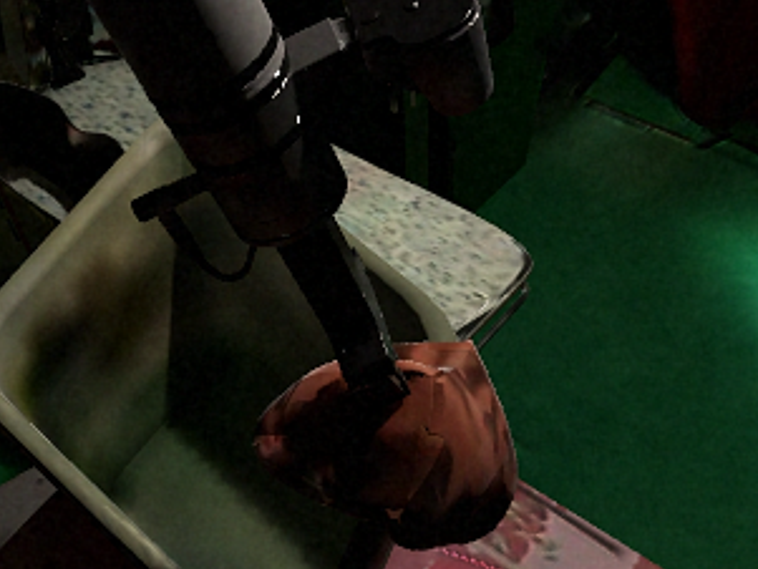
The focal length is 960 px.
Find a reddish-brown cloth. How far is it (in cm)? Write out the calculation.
Position in the image: (321, 439)
Opposite edges: (282, 483), (508, 424)
Apparent size = √((508 − 282)² + (483 − 424)²) = 234 px
Physical size ≈ 14.3 cm
Depth = focal length × physical size / apparent size = 960 × 14.3 / 234 = 58.7 cm
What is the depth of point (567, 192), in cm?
218.9
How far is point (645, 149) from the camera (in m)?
2.252
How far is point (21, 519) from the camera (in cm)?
144.5
